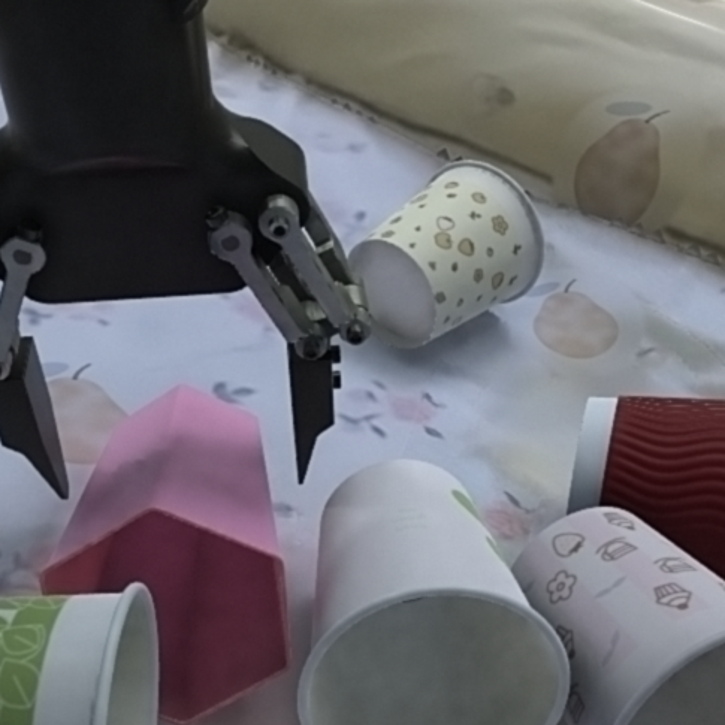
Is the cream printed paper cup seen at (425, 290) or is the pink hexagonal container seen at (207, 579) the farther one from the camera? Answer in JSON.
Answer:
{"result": "cream printed paper cup"}
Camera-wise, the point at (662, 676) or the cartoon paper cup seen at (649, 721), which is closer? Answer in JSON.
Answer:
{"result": "point at (662, 676)"}
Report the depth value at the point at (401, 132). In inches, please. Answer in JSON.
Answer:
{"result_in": 27.3}
